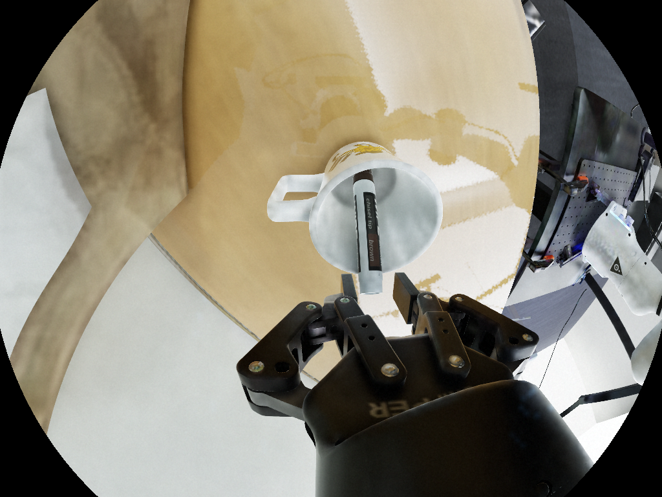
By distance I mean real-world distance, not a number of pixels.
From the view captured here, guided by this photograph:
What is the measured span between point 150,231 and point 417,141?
0.267 metres

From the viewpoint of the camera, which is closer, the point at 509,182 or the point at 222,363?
the point at 509,182

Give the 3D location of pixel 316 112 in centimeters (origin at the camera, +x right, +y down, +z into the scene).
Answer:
(-1.3, -12.0, 18.4)

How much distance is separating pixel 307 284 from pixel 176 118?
26.4 cm

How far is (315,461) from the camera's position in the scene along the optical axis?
1.431 ft

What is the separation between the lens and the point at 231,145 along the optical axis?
19.9 cm

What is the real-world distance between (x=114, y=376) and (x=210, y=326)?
0.626 feet

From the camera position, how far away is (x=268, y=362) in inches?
3.07

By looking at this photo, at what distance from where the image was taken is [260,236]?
0.272 m

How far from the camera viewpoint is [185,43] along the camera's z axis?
0.124m

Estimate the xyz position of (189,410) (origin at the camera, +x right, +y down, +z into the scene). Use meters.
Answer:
(-0.194, 0.222, 0.226)

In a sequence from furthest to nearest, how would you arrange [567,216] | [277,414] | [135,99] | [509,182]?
[567,216], [509,182], [135,99], [277,414]

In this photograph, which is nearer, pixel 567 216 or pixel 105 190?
pixel 105 190

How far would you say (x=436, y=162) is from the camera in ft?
0.708

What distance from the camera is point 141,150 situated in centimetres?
12.7

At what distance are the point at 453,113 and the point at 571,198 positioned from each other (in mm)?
396

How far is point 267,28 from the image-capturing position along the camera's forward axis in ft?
0.424

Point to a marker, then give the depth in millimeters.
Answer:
(365, 254), 170 millimeters
